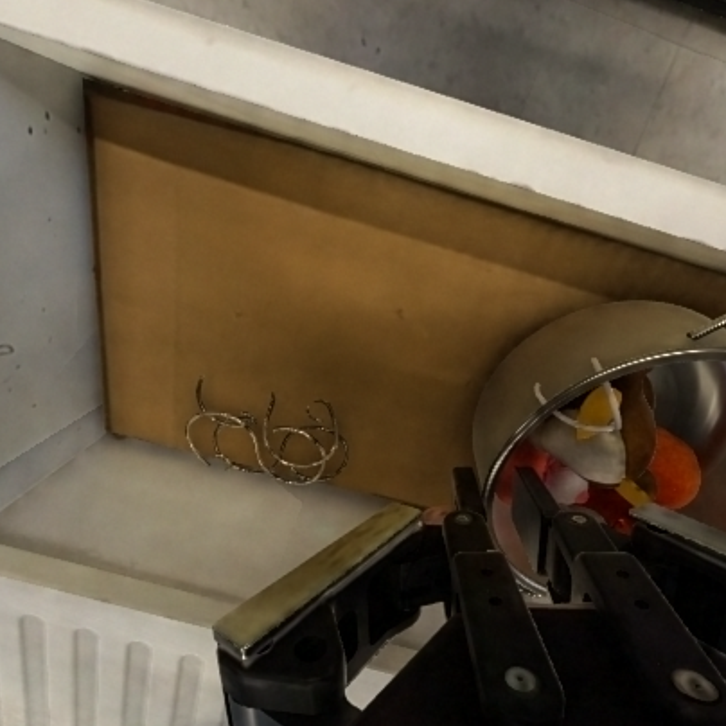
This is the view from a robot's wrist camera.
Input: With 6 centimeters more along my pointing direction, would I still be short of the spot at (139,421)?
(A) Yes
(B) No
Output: (B) No
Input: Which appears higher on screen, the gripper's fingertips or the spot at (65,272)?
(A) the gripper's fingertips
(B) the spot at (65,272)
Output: (B) the spot at (65,272)
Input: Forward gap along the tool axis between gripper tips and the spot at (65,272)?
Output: 1.5 centimeters.
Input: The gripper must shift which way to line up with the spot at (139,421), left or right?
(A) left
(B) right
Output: (A) left
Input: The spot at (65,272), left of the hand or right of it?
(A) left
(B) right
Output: (A) left
